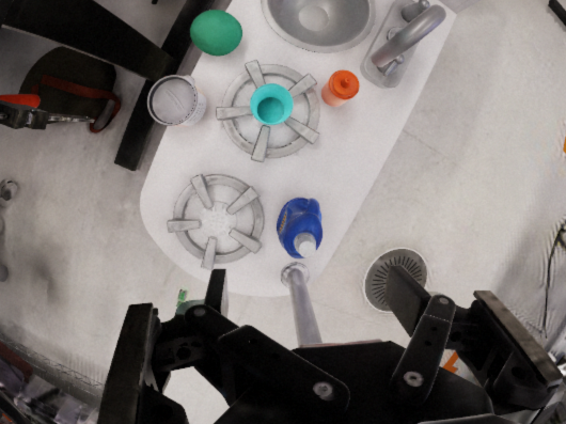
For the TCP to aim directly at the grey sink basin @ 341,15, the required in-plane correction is eleven centimetres right and twenty-seven centimetres up.
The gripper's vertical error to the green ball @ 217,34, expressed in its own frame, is twenty centimetres up.
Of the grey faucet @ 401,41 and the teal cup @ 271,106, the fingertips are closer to the grey faucet.
